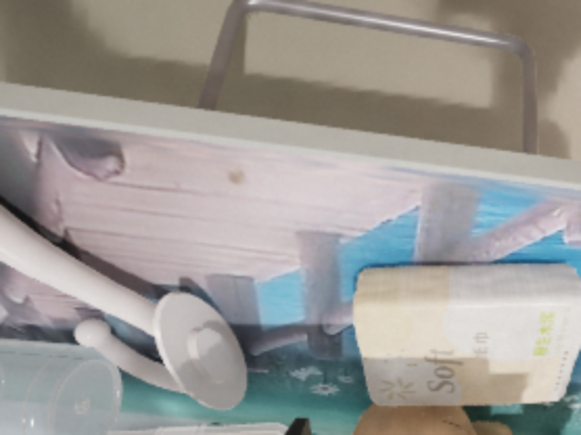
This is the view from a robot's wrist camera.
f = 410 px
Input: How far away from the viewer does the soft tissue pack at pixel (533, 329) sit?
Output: ~95 mm
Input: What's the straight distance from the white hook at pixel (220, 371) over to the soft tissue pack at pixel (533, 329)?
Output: ~100 mm
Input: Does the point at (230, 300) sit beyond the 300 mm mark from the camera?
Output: no
